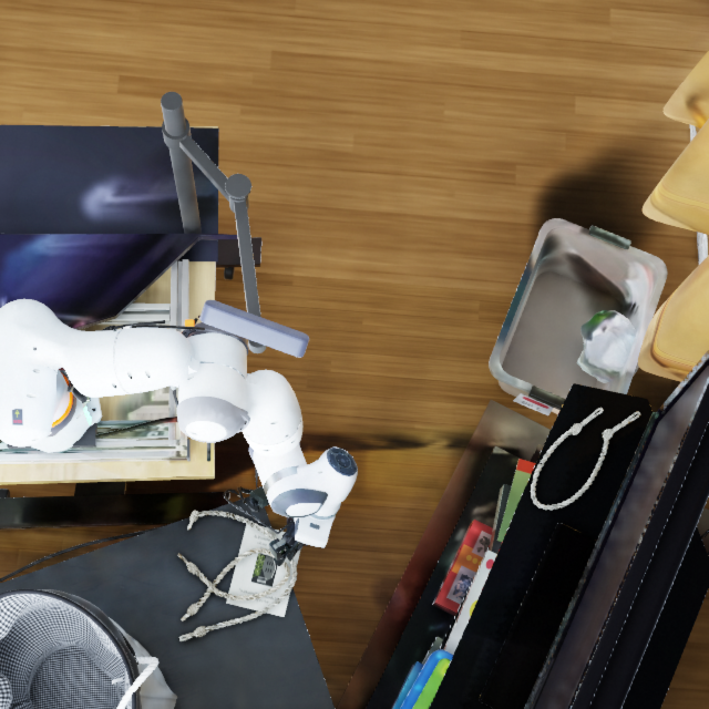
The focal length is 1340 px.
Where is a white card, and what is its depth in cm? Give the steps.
Location: (255, 579)
Edges: (244, 557), (262, 592)
Apparent size = √((262 − 244)² + (592 − 557)²) = 39 px
Physical size ≈ 8.4 cm
Distance from the camera = focal length × physical size ÷ apparent size = 1340 × 8.4 ÷ 39 = 288.6 cm
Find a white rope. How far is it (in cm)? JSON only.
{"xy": [203, 599], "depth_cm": 284.9}
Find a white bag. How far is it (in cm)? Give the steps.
Location: (603, 329)
Edges: (589, 373), (619, 313)
Apparent size = √((619 − 589)² + (373 − 313)²) = 67 px
Physical size ≈ 17.0 cm
Distance from the camera = focal length × physical size ÷ apparent size = 1340 × 17.0 ÷ 67 = 340.0 cm
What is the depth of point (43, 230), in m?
2.769
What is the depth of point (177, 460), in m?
2.657
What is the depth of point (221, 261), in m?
3.464
